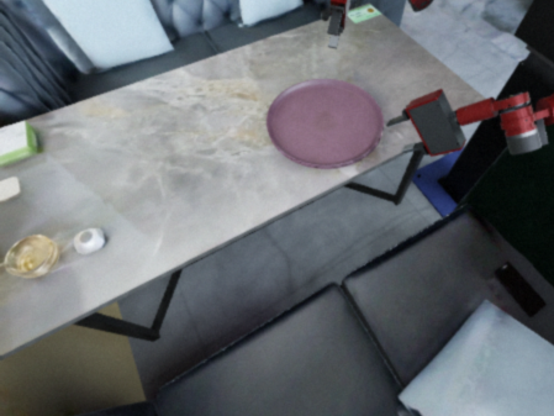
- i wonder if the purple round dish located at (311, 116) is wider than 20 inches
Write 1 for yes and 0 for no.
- 0
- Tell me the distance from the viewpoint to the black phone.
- Around 38.3 inches.
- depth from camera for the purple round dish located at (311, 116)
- Around 37.8 inches.
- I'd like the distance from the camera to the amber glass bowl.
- Around 29.0 inches.
